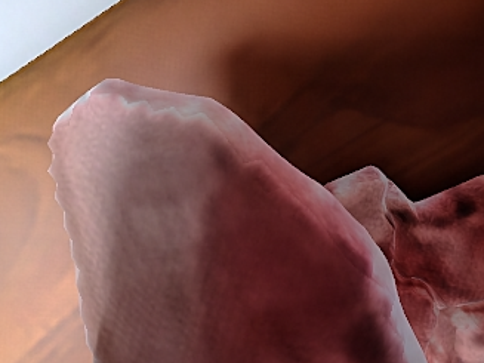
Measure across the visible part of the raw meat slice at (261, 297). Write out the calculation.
Physical span ≈ 5.0 cm
Opposite edges: (86, 337), (390, 269)
Span in the image = √((390 - 86)² + (337 - 269)²) = 312 px
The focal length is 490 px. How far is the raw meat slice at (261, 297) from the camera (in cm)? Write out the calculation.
Distance = focal length · physical span / span in the image = 490 · 5.0 / 312 = 7.9 cm
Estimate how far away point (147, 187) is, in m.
0.07
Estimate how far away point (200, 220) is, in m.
0.07
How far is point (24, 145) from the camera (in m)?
0.14
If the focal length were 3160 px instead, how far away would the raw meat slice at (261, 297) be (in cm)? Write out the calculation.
Distance = focal length · physical span / span in the image = 3160 · 5.0 / 312 = 50.6 cm
